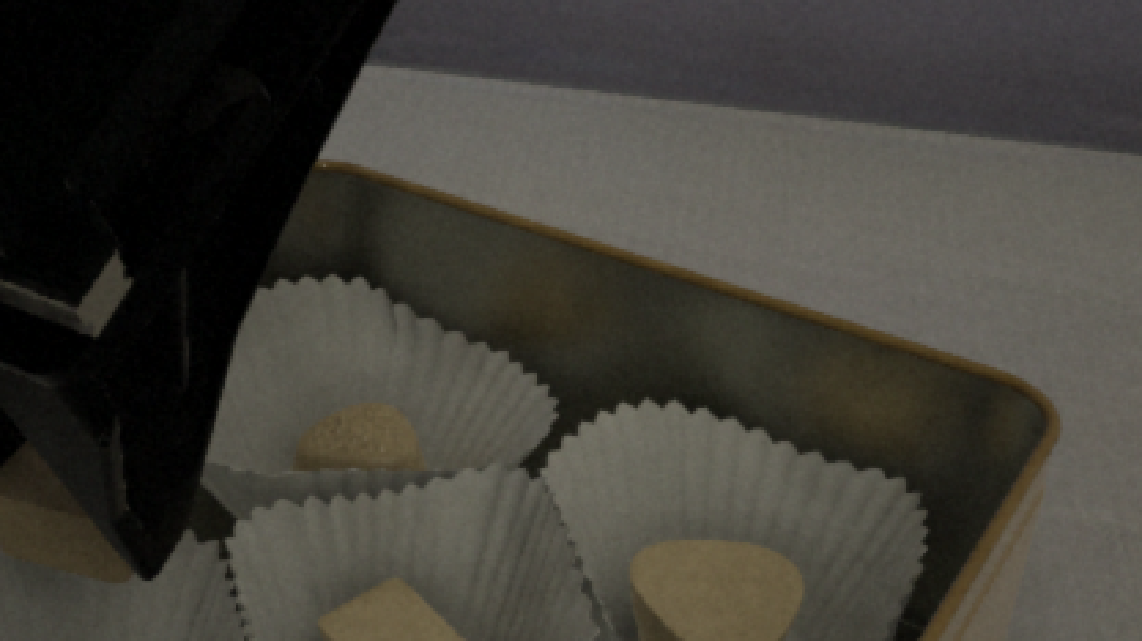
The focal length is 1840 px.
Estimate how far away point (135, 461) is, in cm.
28.0
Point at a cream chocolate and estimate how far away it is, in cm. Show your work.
Pixel: (738, 625)
Opposite edges: (630, 584), (785, 636)
Span in pixels = sqrt((785 - 630)^2 + (636 - 584)^2) = 163 px
Real span: about 3.0 cm
Distance = focal length * real span / span in pixels = 1840 * 3.0 / 163 = 33.9 cm
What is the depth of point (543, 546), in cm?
34.0
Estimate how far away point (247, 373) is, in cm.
40.3
